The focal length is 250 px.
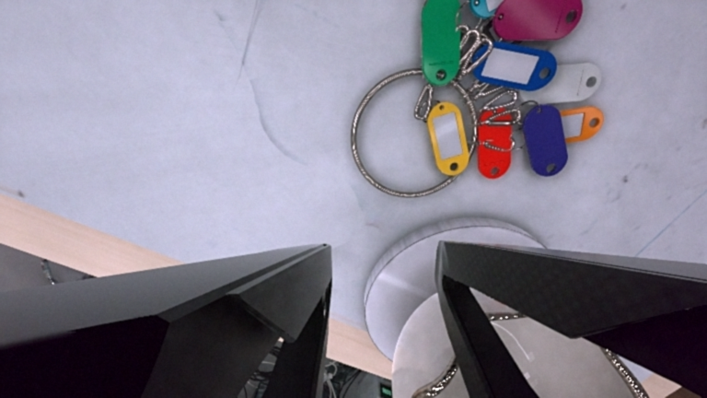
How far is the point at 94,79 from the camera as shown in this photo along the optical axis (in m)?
0.162

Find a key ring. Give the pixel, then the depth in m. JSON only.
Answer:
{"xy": [523, 68], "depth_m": 0.150}

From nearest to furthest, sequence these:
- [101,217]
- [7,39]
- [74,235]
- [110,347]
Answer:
1. [110,347]
2. [7,39]
3. [101,217]
4. [74,235]

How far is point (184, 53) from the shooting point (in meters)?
0.156

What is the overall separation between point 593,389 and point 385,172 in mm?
196

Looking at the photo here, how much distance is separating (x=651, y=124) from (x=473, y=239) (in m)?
0.137

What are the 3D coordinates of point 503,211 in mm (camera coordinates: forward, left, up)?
(192, -114, -9)

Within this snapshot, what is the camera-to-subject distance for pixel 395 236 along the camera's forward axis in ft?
0.661

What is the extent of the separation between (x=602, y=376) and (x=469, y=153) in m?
0.162

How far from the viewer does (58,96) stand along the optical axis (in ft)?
0.544

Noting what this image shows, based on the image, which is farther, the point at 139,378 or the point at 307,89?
the point at 307,89

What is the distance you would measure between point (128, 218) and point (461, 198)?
0.855 feet

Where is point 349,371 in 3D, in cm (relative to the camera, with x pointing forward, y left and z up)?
(115.7, 1.9, -79.5)

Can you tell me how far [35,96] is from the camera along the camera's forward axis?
166 millimetres

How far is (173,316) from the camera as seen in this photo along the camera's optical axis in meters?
0.014

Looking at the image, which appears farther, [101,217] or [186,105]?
[101,217]

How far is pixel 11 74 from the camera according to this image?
0.161 meters

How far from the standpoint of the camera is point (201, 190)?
0.621 ft
